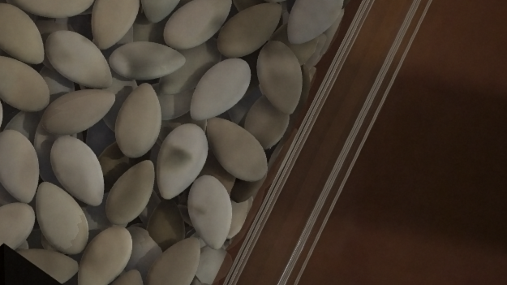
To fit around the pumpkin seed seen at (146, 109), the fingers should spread one centimetre.
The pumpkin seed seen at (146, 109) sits fifty-eight centimetres from the camera.
